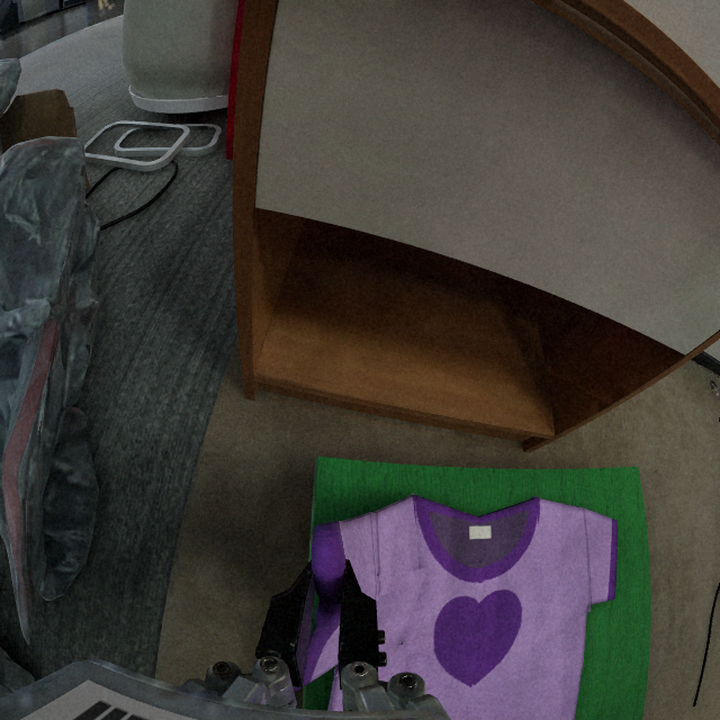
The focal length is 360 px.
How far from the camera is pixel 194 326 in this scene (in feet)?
1.52

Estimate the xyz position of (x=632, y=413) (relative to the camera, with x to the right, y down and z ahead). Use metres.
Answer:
(0.549, 0.107, 0.583)

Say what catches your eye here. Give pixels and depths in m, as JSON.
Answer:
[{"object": "plastic bag", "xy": [64, 537], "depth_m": 0.252}, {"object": "board", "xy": [605, 489], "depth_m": 0.374}]

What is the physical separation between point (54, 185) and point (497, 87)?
530 mm

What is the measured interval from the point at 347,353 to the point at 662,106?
0.36 m

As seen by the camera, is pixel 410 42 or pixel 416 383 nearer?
pixel 410 42

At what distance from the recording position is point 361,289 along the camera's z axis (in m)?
0.46

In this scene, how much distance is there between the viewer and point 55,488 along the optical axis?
25.8 cm

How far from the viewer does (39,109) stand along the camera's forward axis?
357 mm

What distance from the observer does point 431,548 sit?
27.6cm

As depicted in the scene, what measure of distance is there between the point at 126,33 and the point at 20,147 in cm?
44.4

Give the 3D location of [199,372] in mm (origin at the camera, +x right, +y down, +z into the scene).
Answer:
(-205, 17, 434)

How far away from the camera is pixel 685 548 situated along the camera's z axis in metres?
0.46

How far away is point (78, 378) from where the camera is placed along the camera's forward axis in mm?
349

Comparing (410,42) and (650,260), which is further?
(650,260)

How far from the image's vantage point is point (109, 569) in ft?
0.95

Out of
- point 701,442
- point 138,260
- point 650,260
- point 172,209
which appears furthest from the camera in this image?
point 701,442

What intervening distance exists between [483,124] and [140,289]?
509mm
